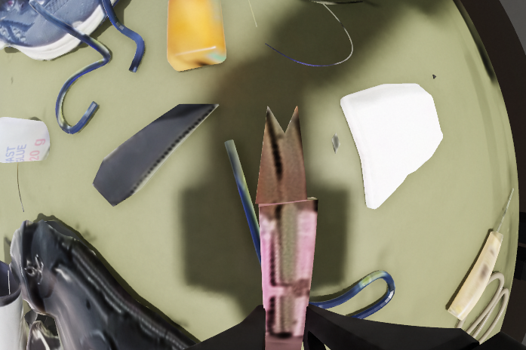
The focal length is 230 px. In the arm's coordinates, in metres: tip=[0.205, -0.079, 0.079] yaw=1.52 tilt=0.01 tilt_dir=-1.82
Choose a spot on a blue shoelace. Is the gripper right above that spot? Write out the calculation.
Blue shoelace: at (238, 166)
Spot straight below the gripper: (274, 269)
Error right in the image ~ -0.025 m
Error up in the image ~ 0.071 m
Image right, in the arm's axes = (cos(yaw), sin(yaw)) = (cos(1.52), sin(1.52)) = (0.051, 0.999)
Image up, in the arm's axes = (-sin(yaw), cos(yaw)) = (-0.999, 0.051)
Move = error right * image right + error up * image up = -0.025 * (0.051, 0.999) + 0.071 * (-0.999, 0.051) = (-0.072, -0.021) m
Target = tip + move = (0.205, -0.079) + (-0.072, -0.021) = (0.133, -0.100) m
Length of the move = sqrt((-0.072)**2 + (-0.021)**2) = 0.075 m
Lined up (within 0.02 m)? 0.075 >= 0.02, so no
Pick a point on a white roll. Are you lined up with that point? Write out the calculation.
White roll: at (14, 287)
Spot straight below the gripper: (274, 269)
Error right in the image ~ -0.264 m
Error up in the image ~ -0.049 m
Image right, in the arm's axes = (cos(yaw), sin(yaw)) = (cos(1.52), sin(1.52)) = (0.051, 0.999)
Image up, in the arm's axes = (-sin(yaw), cos(yaw)) = (-0.999, 0.051)
Move = error right * image right + error up * image up = -0.264 * (0.051, 0.999) + (-0.049) * (-0.999, 0.051) = (0.035, -0.266) m
Target = tip + move = (0.205, -0.079) + (0.035, -0.266) = (0.240, -0.345) m
Length of the move = sqrt(0.035**2 + (-0.266)**2) = 0.268 m
Lined up (within 0.02 m)? 0.268 >= 0.02, so no
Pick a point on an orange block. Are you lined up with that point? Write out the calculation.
Orange block: at (201, 33)
Spot straight below the gripper: (274, 269)
Error right in the image ~ -0.049 m
Error up in the image ~ 0.159 m
Image right, in the arm's axes = (cos(yaw), sin(yaw)) = (cos(1.52), sin(1.52)) = (0.051, 0.999)
Image up, in the arm's axes = (-sin(yaw), cos(yaw)) = (-0.999, 0.051)
Move = error right * image right + error up * image up = -0.049 * (0.051, 0.999) + 0.159 * (-0.999, 0.051) = (-0.161, -0.041) m
Target = tip + move = (0.205, -0.079) + (-0.161, -0.041) = (0.044, -0.120) m
Length of the move = sqrt((-0.161)**2 + (-0.041)**2) = 0.166 m
Lined up (within 0.02 m)? 0.166 >= 0.02, so no
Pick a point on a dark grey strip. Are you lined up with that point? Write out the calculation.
Dark grey strip: at (113, 176)
Spot straight below the gripper: (274, 269)
Error right in the image ~ -0.118 m
Error up in the image ~ 0.065 m
Image right, in the arm's axes = (cos(yaw), sin(yaw)) = (cos(1.52), sin(1.52)) = (0.051, 0.999)
Image up, in the arm's axes = (-sin(yaw), cos(yaw)) = (-0.999, 0.051)
Move = error right * image right + error up * image up = -0.118 * (0.051, 0.999) + 0.065 * (-0.999, 0.051) = (-0.071, -0.115) m
Target = tip + move = (0.205, -0.079) + (-0.071, -0.115) = (0.134, -0.194) m
Length of the move = sqrt((-0.071)**2 + (-0.115)**2) = 0.135 m
Lined up (within 0.02 m)? 0.135 >= 0.02, so no
